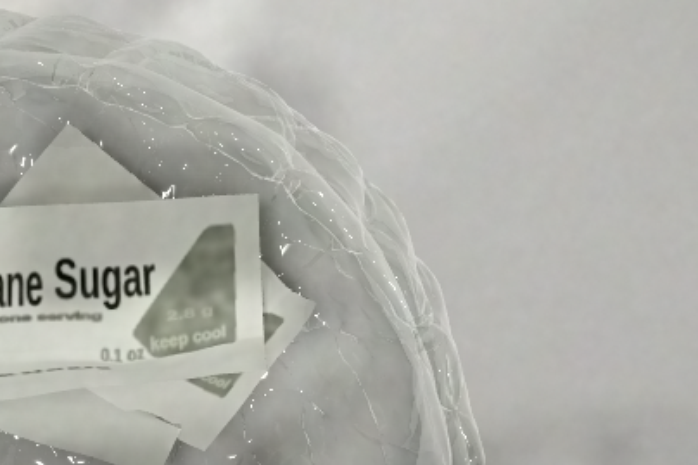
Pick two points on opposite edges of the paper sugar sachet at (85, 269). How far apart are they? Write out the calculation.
Physical span: about 3.2 cm
Edges: (82, 204), (92, 386)
Span in the image = sqrt((92 - 82)^2 + (386 - 204)^2) = 182 px
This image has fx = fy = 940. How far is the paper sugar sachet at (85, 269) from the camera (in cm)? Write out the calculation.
Distance = focal length * physical span / span in the image = 940 * 3.2 / 182 = 16.5 cm
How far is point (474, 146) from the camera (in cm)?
16.3
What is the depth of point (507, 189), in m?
0.17
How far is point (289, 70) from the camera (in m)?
0.16
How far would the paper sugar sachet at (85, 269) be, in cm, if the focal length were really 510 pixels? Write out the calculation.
Distance = focal length * physical span / span in the image = 510 * 3.2 / 182 = 9.0 cm
